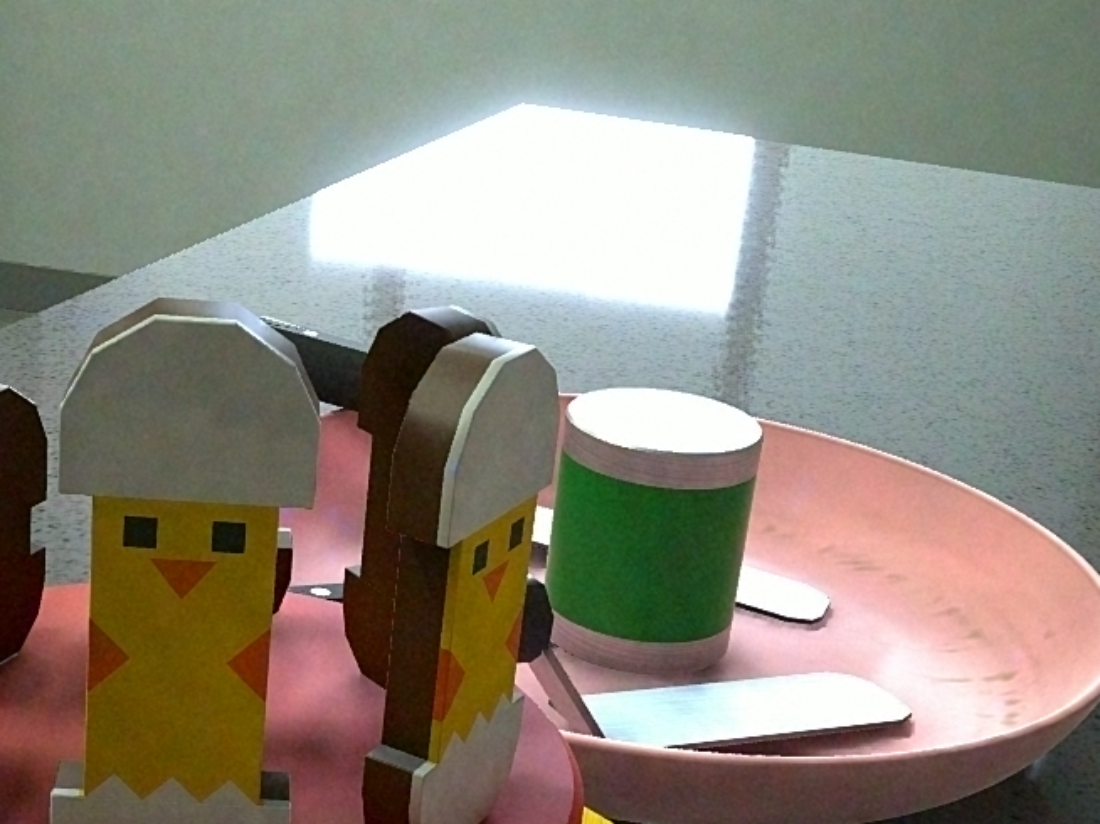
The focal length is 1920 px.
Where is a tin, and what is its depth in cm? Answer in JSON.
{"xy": [623, 490], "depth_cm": 45.2}
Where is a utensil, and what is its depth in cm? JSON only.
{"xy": [648, 710], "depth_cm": 44.2}
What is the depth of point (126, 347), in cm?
18.7
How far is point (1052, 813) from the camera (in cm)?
43.5
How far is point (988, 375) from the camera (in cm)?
76.0
